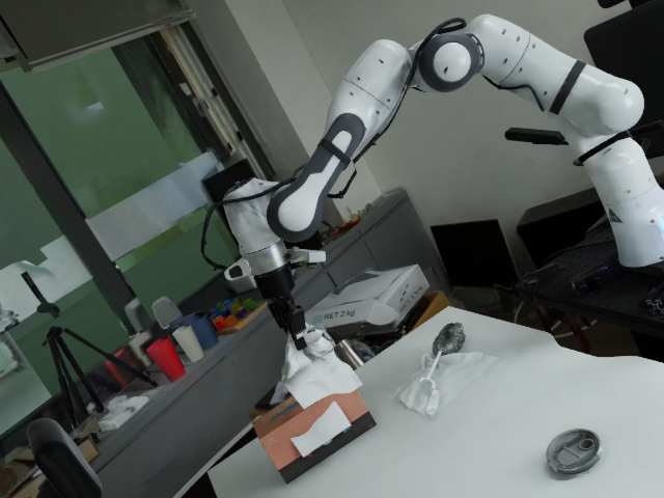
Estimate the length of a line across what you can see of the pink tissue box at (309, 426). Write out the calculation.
Real span ≈ 23.5 cm
Endpoints: (267, 454), (359, 395)
Span in pixels = √((359 - 267)² + (454 - 395)²) = 109 px
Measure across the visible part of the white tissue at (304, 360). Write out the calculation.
Real span ≈ 14.7 cm
Endpoints: (287, 338), (331, 394)
Span in pixels = √((331 - 287)² + (394 - 338)²) = 71 px
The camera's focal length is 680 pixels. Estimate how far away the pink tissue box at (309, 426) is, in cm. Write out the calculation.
Distance from the camera = focal length · real span / span in pixels = 680 · 23.5 / 109 = 146.6 cm
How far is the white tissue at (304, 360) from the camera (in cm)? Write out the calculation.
Distance from the camera = focal length · real span / span in pixels = 680 · 14.7 / 71 = 140.8 cm
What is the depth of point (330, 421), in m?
1.482
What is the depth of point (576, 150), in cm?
140.4
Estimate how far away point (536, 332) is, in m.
1.539
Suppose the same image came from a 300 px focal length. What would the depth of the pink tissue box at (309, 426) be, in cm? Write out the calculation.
Distance from the camera = focal length · real span / span in pixels = 300 · 23.5 / 109 = 64.7 cm
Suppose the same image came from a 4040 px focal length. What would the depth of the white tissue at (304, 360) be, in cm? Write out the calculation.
Distance from the camera = focal length · real span / span in pixels = 4040 · 14.7 / 71 = 836.5 cm
